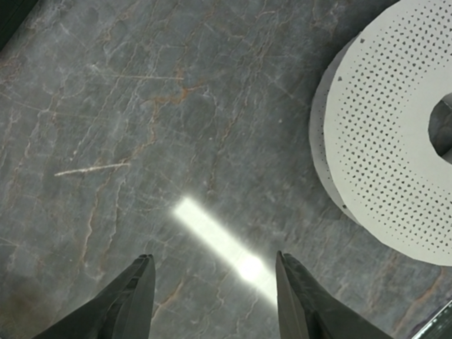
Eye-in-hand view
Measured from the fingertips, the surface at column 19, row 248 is 30.5cm away.
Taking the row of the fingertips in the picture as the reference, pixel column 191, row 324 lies below it.
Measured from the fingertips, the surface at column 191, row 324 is 26.6cm away.
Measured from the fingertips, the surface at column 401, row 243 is 20.7cm away.
